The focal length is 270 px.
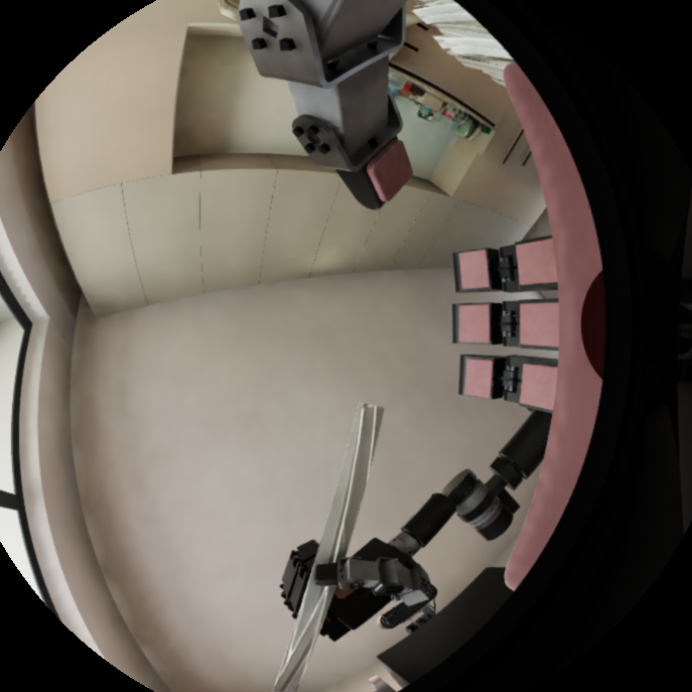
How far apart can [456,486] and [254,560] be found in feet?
4.447

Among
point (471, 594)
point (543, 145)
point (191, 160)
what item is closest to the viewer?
point (543, 145)

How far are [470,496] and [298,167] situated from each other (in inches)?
75.96

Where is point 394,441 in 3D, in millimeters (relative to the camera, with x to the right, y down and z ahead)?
(340, 669, 1791)

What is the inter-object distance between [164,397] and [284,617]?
1.519 metres

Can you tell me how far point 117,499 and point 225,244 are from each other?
1.826 m

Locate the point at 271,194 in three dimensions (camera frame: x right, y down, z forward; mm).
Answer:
(-495, -1013, 1568)

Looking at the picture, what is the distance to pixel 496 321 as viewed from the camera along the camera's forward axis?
0.150 m

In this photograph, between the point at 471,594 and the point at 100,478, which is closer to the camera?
the point at 471,594

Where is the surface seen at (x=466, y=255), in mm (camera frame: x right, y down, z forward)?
(76, -56, 151)

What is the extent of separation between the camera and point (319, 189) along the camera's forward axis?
170.7 cm

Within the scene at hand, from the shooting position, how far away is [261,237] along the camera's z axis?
1827 mm

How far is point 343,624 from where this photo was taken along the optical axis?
0.704 feet

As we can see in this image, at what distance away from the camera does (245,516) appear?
122.1 cm

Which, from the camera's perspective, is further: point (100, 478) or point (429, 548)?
point (429, 548)

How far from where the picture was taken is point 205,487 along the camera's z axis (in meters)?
1.237

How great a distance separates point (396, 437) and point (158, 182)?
2251 millimetres

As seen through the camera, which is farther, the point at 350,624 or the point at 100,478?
the point at 100,478

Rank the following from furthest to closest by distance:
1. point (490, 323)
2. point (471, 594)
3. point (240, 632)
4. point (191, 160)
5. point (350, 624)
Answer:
point (191, 160) > point (240, 632) > point (471, 594) > point (350, 624) > point (490, 323)

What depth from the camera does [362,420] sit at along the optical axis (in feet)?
1.093

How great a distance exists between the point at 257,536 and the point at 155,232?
1.932 m

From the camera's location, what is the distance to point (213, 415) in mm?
1492

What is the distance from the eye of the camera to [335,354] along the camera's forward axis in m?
2.066
